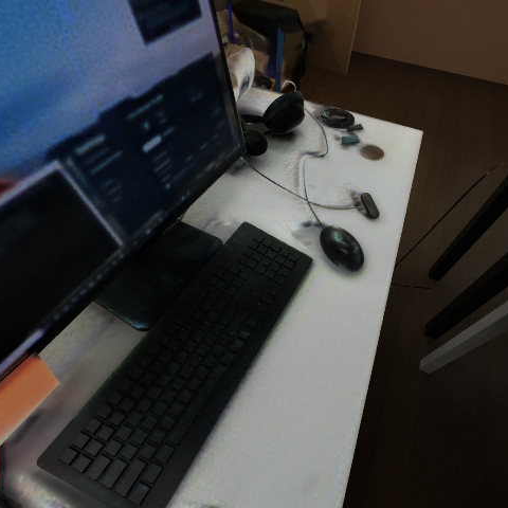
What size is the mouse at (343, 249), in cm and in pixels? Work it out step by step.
Physical span ≈ 10.2 cm
Edge pixels: (322, 229), (361, 267)
Span in pixels = √((361 − 322)² + (267 − 229)²) = 54 px
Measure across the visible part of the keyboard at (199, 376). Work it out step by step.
Physical span ≈ 15.9 cm
Edge pixels: (139, 340), (232, 396)
Span in pixels = √((232 − 139)² + (396 − 340)²) = 109 px
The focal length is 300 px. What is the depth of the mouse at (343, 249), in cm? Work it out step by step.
Depth = focal length × physical span ÷ span in pixels = 300 × 10.2 ÷ 54 = 56.7 cm
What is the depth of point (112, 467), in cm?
36.3
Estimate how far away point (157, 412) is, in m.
0.399
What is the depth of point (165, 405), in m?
0.404
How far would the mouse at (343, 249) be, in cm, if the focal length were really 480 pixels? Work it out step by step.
Depth = focal length × physical span ÷ span in pixels = 480 × 10.2 ÷ 54 = 90.7 cm
